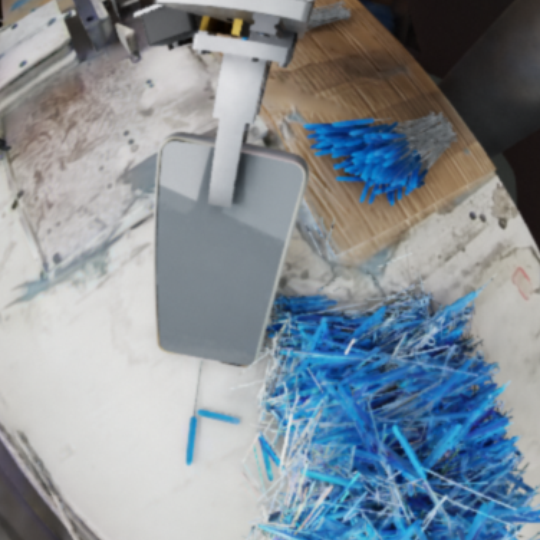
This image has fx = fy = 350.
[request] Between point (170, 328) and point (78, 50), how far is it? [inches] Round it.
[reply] 13in
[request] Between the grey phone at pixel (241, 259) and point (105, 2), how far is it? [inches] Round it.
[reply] 13in
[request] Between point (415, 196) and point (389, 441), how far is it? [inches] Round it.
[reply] 9in
